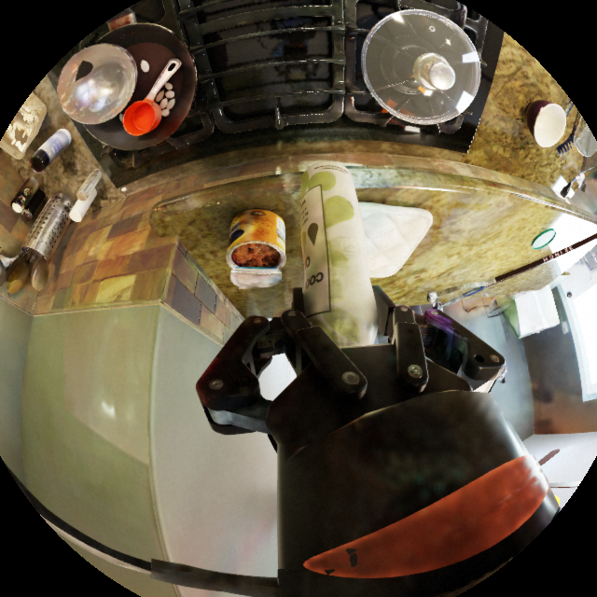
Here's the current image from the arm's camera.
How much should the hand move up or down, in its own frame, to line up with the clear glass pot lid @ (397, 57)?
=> Up 28.0cm.
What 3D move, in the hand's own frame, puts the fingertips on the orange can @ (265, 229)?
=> Left 6.7cm, then up 3.2cm, then forward 14.7cm.
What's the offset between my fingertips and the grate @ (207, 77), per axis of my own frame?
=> Left 14.7cm, then up 26.2cm, then forward 15.0cm.
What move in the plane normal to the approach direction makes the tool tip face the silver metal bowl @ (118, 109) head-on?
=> Left 27.2cm, then up 23.5cm.
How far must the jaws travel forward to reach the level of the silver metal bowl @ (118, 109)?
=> Around 11.3cm.
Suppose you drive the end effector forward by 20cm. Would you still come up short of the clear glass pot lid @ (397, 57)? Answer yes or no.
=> No.
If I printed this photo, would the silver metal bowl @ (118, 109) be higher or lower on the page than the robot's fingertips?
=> Higher.
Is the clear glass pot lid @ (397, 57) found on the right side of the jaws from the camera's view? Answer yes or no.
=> Yes.
